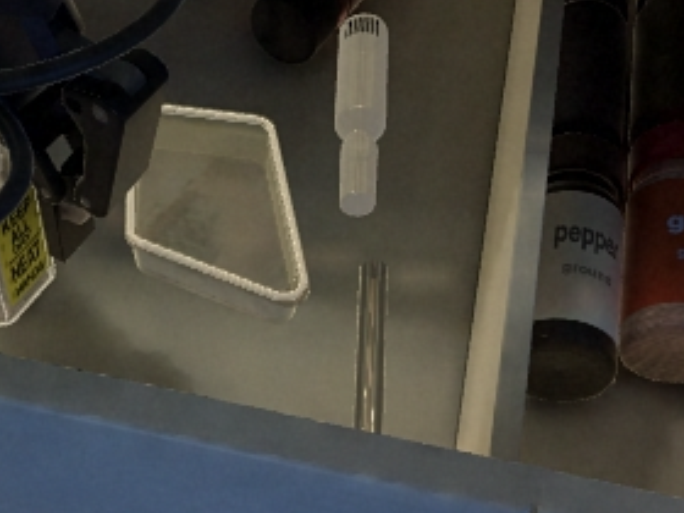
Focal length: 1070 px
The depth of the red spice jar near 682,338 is 44cm.
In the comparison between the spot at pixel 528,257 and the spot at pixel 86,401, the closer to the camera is the spot at pixel 86,401.
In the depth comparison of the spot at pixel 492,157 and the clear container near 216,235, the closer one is the clear container near 216,235.
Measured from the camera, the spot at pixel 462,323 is 47cm away.
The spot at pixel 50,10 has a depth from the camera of 32cm.
